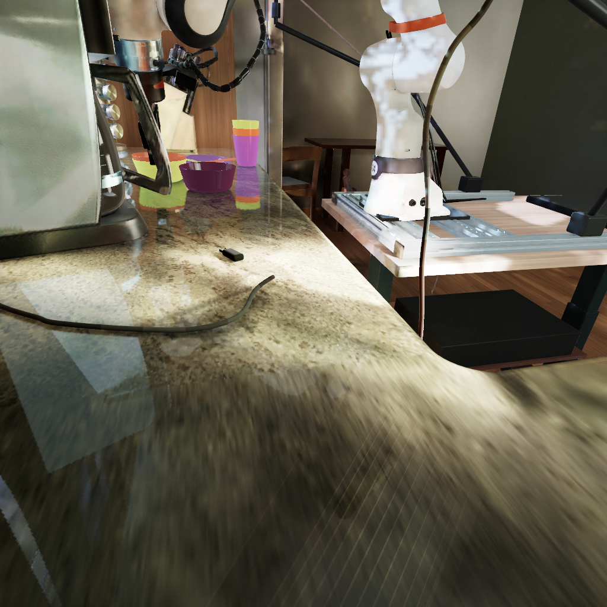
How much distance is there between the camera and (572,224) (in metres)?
0.92

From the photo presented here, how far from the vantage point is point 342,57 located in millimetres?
1243

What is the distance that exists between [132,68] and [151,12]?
0.09 m

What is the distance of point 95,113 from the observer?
45.2 cm

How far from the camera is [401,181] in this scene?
3.067 ft

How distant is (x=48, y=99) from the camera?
0.42 meters

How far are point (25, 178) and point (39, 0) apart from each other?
178mm

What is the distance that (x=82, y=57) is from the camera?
0.42 metres

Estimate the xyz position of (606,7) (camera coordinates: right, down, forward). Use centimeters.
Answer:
(35.1, -34.3, 44.7)

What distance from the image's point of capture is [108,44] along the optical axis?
0.45m

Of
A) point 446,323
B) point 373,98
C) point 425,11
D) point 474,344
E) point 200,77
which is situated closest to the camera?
point 200,77

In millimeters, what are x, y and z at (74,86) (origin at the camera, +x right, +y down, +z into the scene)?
(-255, -242, 431)

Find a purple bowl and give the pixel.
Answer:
[214, 176]

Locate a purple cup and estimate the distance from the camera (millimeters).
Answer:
(249, 158), 1128 millimeters

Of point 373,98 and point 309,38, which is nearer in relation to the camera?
point 373,98

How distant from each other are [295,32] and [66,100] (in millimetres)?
991

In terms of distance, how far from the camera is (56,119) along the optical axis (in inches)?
17.07

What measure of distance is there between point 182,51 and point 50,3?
1026mm

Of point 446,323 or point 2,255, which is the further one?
point 446,323

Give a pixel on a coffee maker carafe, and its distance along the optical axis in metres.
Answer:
(114, 182), 0.526 metres
